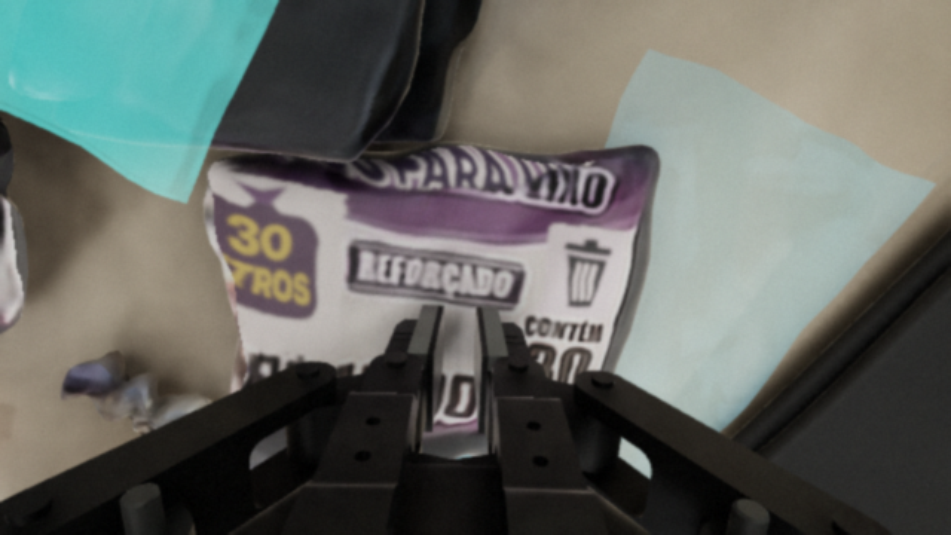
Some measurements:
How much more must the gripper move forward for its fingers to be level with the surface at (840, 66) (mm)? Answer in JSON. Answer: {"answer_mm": 57}
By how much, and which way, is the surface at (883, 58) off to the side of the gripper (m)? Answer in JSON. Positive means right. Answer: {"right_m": 0.158}
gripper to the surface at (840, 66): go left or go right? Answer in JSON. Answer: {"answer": "right"}
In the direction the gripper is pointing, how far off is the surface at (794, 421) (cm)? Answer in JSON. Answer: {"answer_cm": 3.6}
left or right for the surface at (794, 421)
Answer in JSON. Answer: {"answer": "right"}
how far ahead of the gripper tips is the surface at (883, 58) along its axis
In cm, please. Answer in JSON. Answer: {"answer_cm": 5.7}
